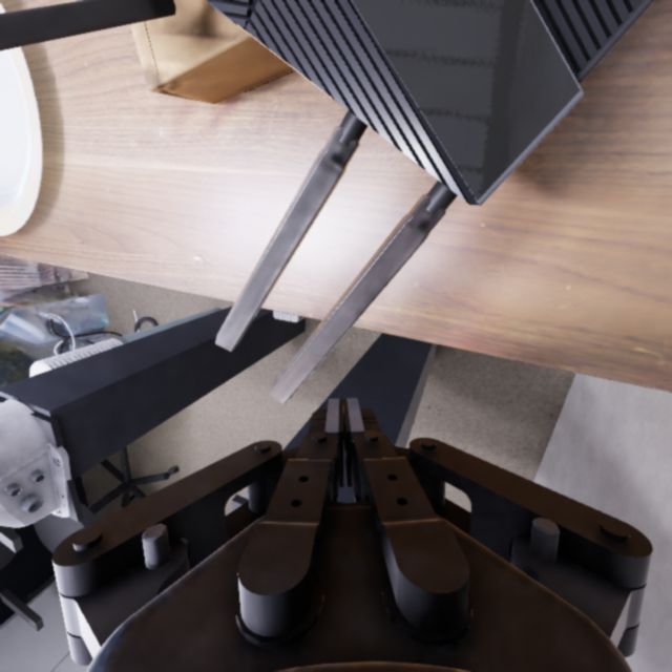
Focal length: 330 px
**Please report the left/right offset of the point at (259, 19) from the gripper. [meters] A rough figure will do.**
left by 0.04

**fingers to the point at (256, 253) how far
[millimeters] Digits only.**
186

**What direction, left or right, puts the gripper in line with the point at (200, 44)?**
left

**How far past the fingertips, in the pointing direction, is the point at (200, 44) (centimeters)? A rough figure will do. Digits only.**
8

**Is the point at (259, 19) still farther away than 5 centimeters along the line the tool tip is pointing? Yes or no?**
no

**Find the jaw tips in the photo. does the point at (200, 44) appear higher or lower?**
higher

